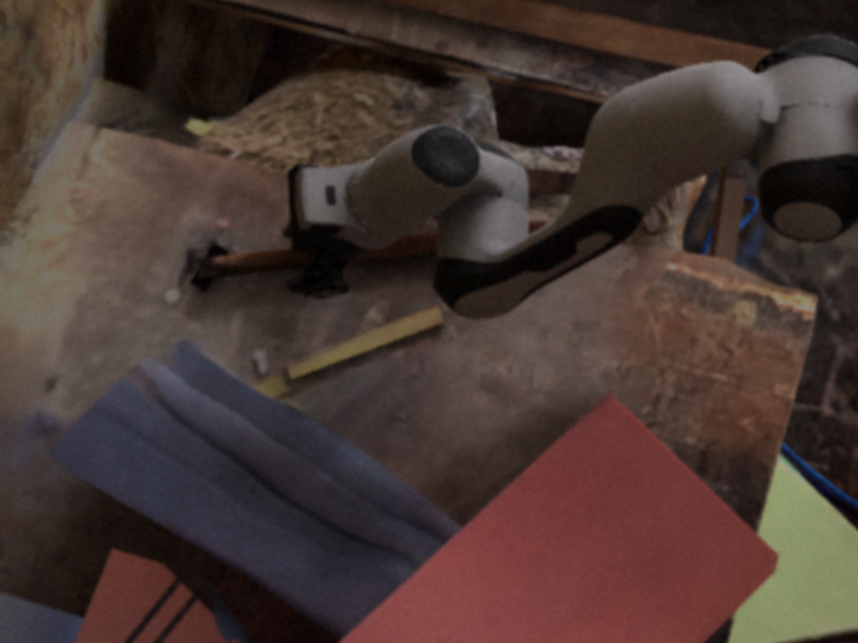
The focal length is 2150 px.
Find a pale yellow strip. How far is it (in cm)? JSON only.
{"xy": [370, 341], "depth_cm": 242.9}
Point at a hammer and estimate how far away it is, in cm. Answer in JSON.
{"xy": [261, 259], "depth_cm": 244.5}
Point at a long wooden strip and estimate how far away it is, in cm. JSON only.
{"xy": [663, 52], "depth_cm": 251.6}
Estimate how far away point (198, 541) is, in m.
2.267
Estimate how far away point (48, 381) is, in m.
2.439
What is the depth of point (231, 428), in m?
2.349
